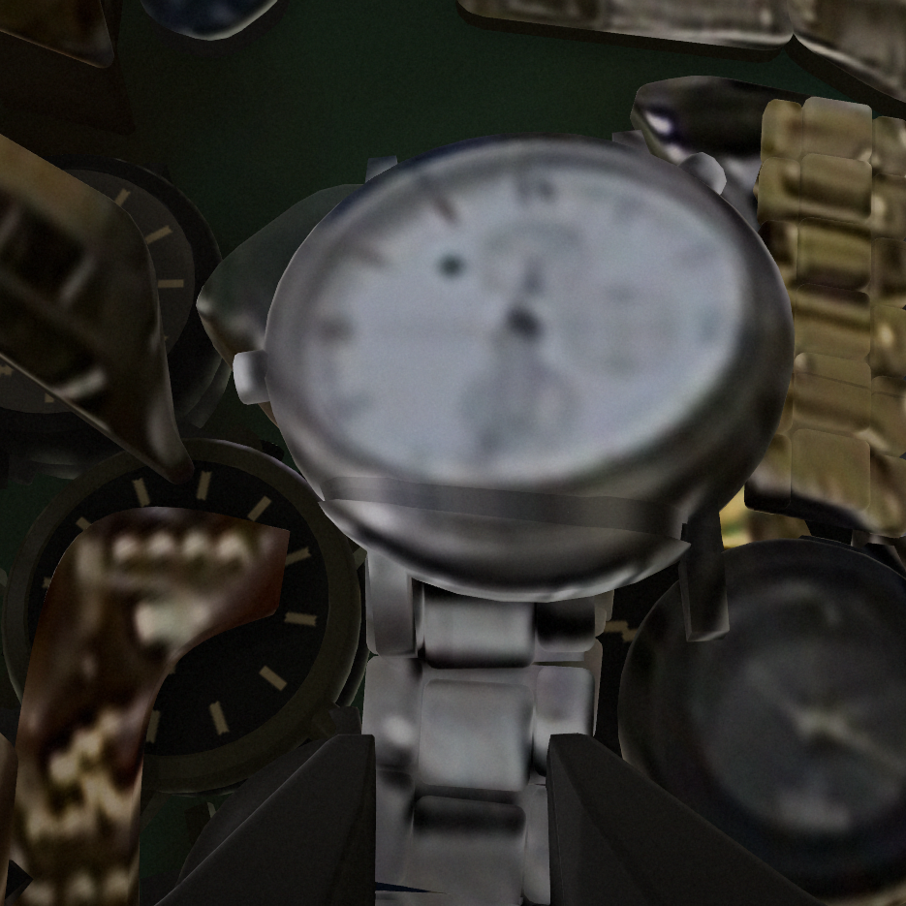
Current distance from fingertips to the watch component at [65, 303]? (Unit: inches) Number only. 2.5
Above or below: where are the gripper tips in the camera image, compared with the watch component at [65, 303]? below
